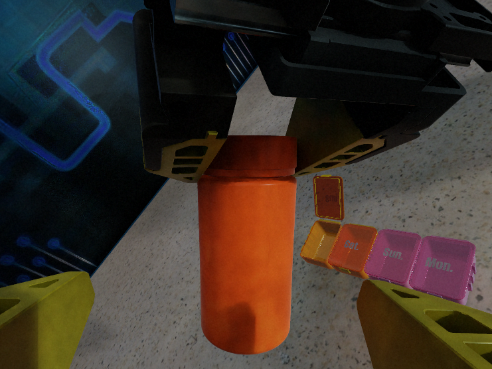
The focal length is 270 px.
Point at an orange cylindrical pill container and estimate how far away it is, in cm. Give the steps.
Position in the image: (232, 282)
Edges: (199, 264), (292, 265)
Size in pixels = √((292 − 199)² + (265 − 264)²) = 93 px
Real size ≈ 4.8 cm
Depth = focal length × real size ÷ size in pixels = 270 × 4.8 ÷ 93 = 13.9 cm
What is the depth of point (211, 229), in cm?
13.2
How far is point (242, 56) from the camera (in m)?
0.66
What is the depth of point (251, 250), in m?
0.13
